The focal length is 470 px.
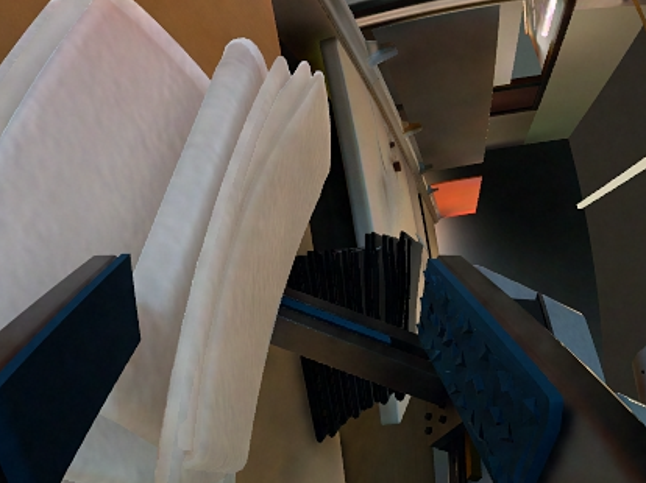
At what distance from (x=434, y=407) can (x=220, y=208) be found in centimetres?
14.8

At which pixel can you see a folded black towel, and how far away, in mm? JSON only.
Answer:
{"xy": [412, 256], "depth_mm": 436}

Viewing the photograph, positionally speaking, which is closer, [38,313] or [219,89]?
[38,313]

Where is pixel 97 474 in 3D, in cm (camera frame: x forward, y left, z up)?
(10.3, 5.9, -6.1)

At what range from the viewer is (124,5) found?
0.135 meters

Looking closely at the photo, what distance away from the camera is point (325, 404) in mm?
410

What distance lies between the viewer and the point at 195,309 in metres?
0.116

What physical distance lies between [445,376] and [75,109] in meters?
0.116

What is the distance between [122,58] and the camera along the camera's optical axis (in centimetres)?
13.3

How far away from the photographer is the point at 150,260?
116mm

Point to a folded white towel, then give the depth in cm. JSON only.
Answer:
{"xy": [259, 198], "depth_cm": 14.5}

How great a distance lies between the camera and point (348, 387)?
0.405 metres

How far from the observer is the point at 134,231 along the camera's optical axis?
131 millimetres

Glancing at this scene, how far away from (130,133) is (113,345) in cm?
7.9

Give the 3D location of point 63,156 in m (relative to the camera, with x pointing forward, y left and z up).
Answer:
(0.111, 0.068, 0.025)

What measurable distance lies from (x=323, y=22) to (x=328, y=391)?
737mm

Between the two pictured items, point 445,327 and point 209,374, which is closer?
point 445,327

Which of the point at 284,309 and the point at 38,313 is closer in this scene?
the point at 38,313

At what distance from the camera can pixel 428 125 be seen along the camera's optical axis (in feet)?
5.595
